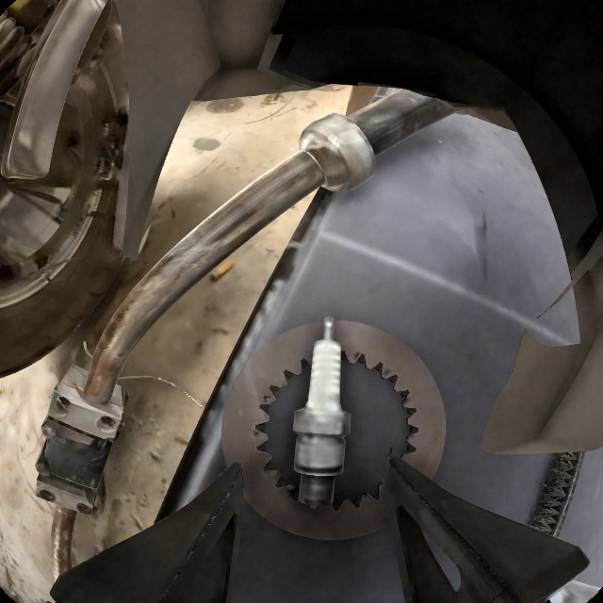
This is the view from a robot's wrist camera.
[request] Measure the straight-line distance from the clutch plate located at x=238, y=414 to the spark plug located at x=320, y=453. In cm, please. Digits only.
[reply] 3.8
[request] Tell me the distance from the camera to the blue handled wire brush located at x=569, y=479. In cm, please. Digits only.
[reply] 8.5
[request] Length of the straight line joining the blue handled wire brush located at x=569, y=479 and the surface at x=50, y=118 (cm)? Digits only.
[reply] 37.5
